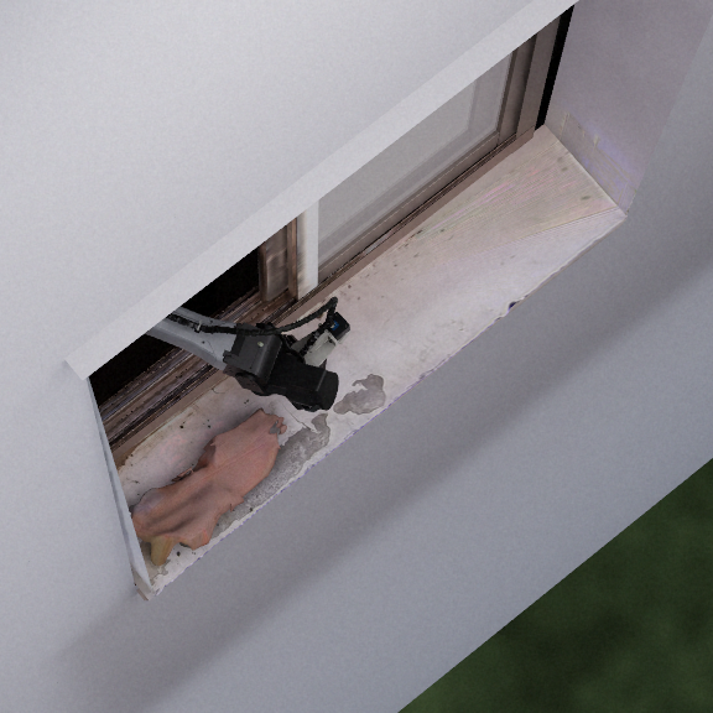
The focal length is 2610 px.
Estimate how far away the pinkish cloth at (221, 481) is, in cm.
399.4
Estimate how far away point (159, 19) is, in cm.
223.1
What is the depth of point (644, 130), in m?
3.77
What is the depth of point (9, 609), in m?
3.54
